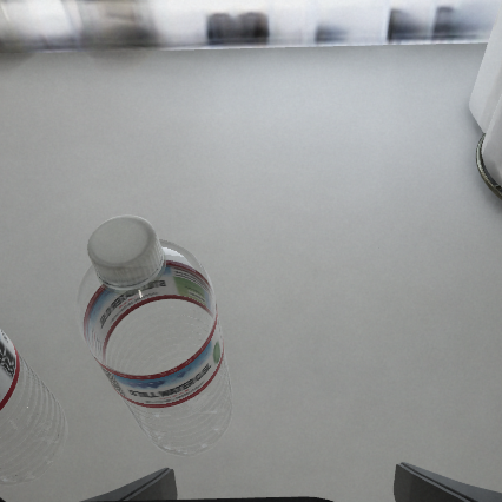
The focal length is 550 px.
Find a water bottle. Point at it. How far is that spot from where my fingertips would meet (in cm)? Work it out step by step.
Where the fingertips would meet: at (285, 477), depth ≈ 15.7 cm
Water bottle: at (166, 390), depth ≈ 26.5 cm
Forward = object depth - fingertip depth = 26.5 - 15.7 = 10.8 cm
Right of the fingertips ≈ -5.4 cm
Down from the fingertips ≈ 0.2 cm
Straight-line distance = √(forward² + right² + down²) = √(10.8² + (-5.4)² + 0.2²) = 12.1 cm
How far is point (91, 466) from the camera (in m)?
0.361
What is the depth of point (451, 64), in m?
0.611
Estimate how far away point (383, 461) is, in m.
0.360
